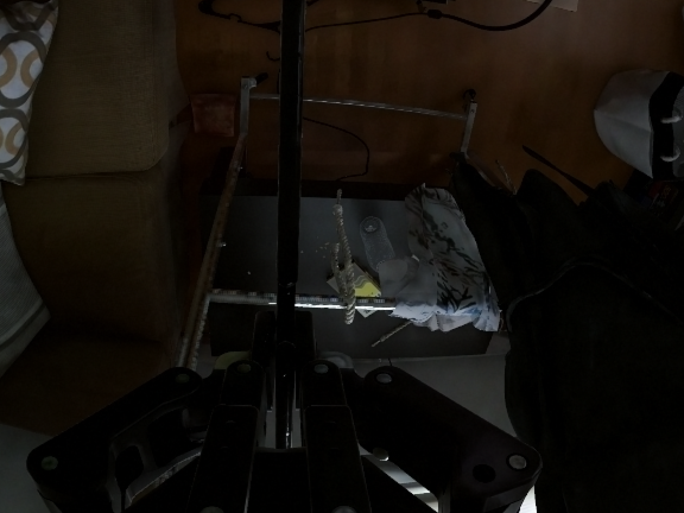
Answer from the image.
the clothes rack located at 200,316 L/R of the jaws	left
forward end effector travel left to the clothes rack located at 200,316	37.1 cm
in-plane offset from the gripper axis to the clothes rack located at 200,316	12.4 cm to the left, 19.8 cm down
